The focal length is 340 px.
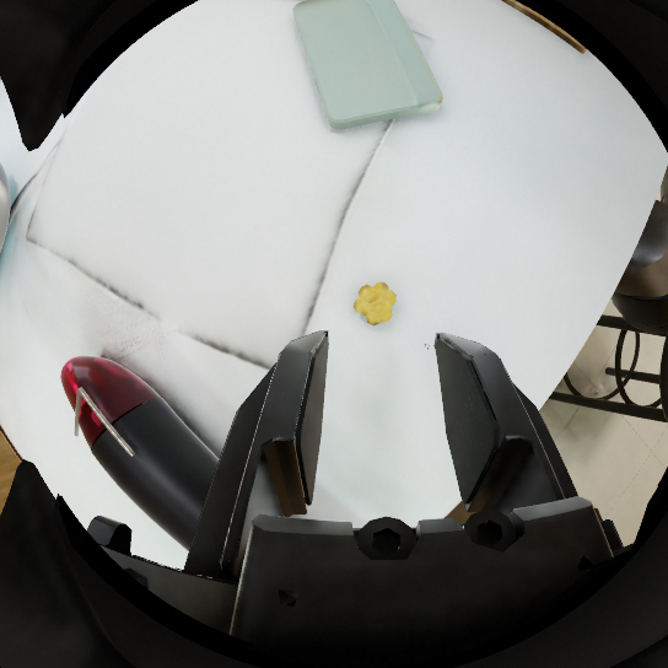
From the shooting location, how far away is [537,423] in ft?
0.209

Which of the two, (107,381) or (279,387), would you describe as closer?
(279,387)

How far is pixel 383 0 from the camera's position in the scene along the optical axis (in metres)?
0.119

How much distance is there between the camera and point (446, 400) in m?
0.091

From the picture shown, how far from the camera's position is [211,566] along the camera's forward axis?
42mm

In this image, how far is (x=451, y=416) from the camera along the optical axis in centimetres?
8.5

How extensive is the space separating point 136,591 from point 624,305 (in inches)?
13.44

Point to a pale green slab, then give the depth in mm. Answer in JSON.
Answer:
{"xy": [359, 90], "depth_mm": 125}

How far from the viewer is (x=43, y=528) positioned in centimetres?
1.0

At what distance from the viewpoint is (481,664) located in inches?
0.36

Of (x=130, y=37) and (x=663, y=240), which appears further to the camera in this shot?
(x=663, y=240)

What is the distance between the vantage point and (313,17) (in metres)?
0.123

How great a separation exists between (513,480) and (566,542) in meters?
0.039

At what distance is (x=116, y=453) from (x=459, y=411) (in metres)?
0.122

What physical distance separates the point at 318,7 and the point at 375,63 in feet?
0.174

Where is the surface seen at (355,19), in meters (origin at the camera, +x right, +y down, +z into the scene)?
(0.009, -0.158, 0.122)

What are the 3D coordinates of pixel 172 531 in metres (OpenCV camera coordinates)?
(-0.064, 0.079, 0.111)

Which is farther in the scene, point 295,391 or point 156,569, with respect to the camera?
point 295,391
